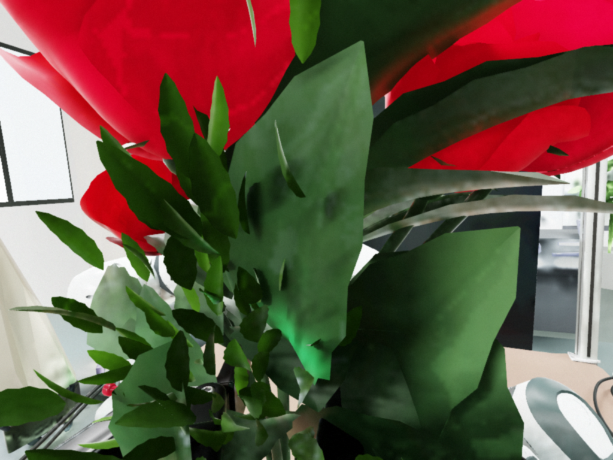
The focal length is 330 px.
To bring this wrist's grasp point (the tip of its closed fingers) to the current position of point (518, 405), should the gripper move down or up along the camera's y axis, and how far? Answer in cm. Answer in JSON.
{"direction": "down", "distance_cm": 16.2}

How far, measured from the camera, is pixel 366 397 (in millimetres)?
83

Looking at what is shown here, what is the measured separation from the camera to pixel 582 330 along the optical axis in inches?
36.85

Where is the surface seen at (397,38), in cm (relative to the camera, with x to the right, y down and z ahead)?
(2.0, -4.2, 7.2)

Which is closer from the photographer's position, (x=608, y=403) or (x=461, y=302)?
(x=461, y=302)

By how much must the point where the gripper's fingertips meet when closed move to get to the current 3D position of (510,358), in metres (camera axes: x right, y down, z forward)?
(0.612, 0.316, 0.820)

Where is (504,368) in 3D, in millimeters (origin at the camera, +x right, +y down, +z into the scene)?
(40, 28, 67)

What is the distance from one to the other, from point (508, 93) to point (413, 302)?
0.05m

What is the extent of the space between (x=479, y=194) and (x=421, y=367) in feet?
0.22

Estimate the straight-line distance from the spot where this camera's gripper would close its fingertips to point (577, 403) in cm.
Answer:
45.4

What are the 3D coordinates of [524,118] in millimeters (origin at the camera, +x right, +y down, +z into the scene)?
(58, -30, 89)

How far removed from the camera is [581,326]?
3.069 ft

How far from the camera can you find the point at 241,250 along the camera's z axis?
7.5 cm

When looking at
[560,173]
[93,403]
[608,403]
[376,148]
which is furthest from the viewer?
[608,403]

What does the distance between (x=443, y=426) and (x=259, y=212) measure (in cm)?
5.9

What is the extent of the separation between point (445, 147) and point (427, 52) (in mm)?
25

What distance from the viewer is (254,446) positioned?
0.281 ft

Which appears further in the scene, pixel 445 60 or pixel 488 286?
pixel 445 60

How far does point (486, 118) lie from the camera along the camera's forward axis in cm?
8.4

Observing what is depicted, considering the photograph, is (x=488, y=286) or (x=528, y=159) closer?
(x=488, y=286)

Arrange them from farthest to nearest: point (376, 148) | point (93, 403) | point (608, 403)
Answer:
point (608, 403), point (376, 148), point (93, 403)

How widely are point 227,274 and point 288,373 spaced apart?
0.04 metres

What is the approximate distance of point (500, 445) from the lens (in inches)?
2.63

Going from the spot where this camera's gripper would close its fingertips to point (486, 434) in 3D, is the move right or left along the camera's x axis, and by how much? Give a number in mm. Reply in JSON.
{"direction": "right", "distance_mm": 48}

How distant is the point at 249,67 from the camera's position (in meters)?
0.07

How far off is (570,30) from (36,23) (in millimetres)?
117

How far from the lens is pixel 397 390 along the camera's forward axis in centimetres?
8.1
